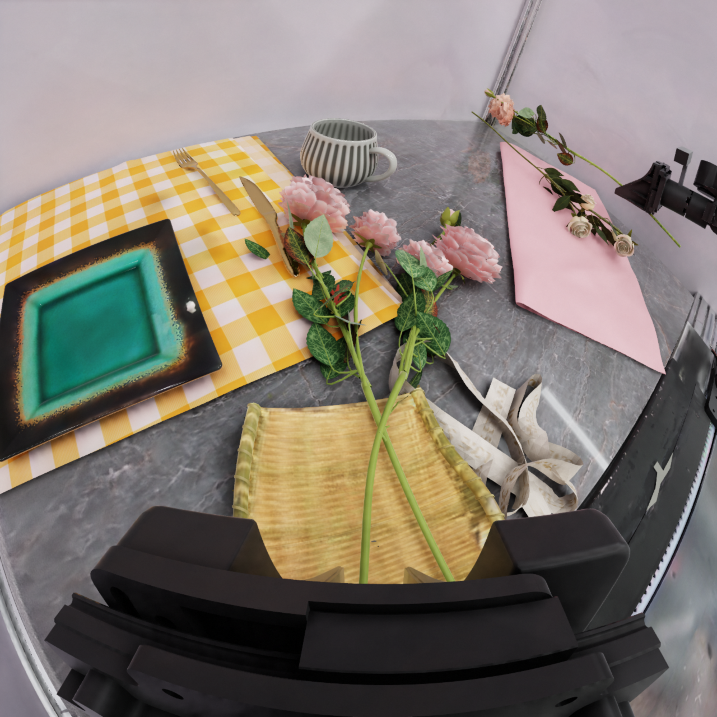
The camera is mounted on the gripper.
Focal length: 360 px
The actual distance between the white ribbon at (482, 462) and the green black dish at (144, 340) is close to 29.3 cm.
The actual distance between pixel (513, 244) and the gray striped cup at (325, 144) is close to 27.7 cm.
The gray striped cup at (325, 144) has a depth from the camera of 39.6 cm.
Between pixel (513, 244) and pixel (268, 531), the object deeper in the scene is pixel (513, 244).
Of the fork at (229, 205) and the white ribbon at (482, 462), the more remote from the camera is the fork.
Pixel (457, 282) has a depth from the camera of 38.8 cm.
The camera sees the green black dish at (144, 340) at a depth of 27.1 cm.
